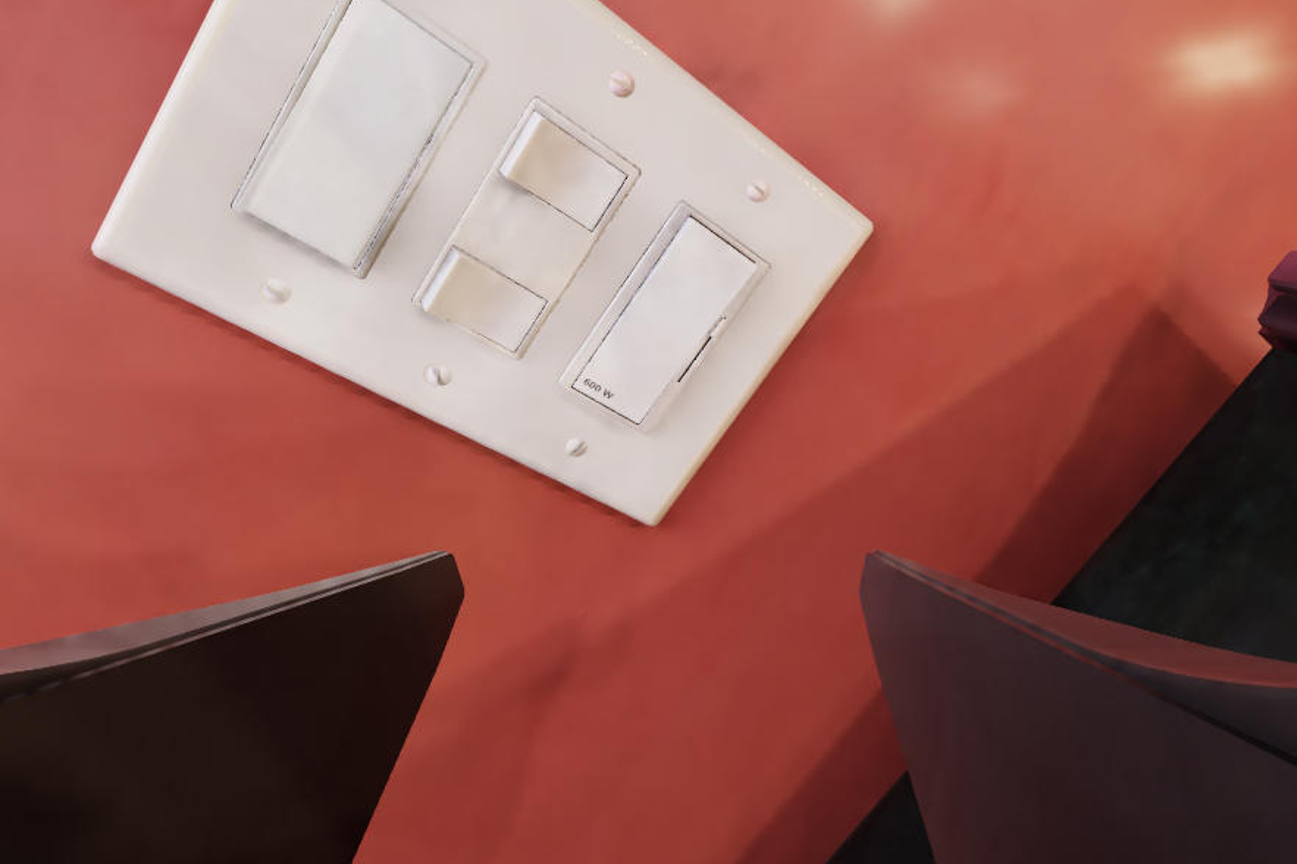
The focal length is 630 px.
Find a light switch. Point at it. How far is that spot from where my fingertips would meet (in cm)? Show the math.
Where the fingertips would meet: pixel (660, 575), depth ~ 11.4 cm
Light switch: pixel (492, 222), depth ~ 16.9 cm
Forward = object depth - fingertip depth = 16.9 - 11.4 = 5.5 cm
Right of the fingertips ~ -4.9 cm
Down from the fingertips ~ -7.5 cm
Distance = sqrt(forward**2 + right**2 + down**2) = sqrt(5.5**2 + (-4.9)**2 + (-7.5)**2) = 10.5 cm
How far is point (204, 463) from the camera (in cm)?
18.3
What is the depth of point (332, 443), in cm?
18.8
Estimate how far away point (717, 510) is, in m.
0.223
